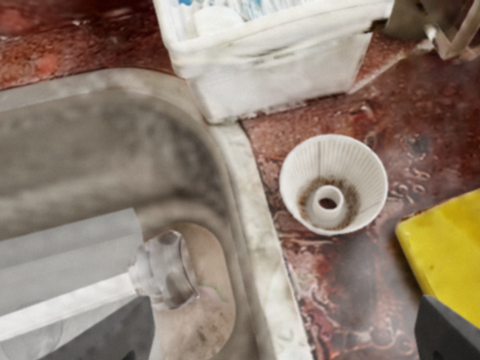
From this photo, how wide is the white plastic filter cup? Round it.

Approximately 6 centimetres.

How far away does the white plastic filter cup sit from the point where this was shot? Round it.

I'd estimate 26 centimetres.

